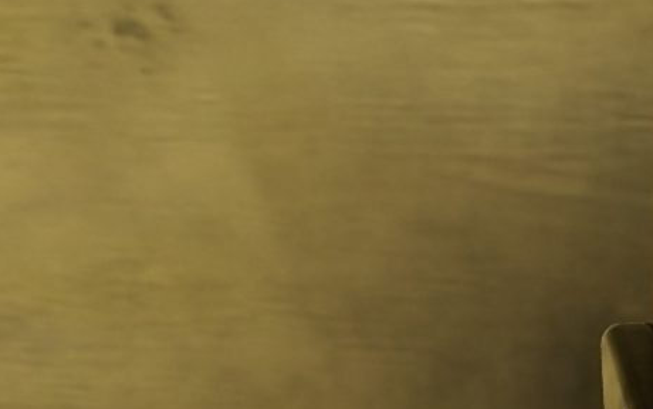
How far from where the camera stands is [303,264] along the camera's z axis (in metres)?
0.305

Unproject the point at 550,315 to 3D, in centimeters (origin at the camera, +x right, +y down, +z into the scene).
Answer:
(5.3, 2.6, 30.4)

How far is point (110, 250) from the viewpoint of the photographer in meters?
0.307

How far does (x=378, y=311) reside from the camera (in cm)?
30.7

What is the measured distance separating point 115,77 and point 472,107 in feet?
0.265

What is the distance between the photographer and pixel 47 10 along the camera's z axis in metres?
0.291

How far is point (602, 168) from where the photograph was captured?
0.959 feet

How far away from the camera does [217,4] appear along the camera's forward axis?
0.943 feet

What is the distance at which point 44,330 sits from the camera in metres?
0.314

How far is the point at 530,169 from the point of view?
294mm

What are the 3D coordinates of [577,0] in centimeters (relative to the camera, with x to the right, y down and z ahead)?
(5.6, -4.5, 28.1)

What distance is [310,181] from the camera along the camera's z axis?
0.979ft

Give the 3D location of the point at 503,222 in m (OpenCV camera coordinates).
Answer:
(0.041, 0.004, 0.298)
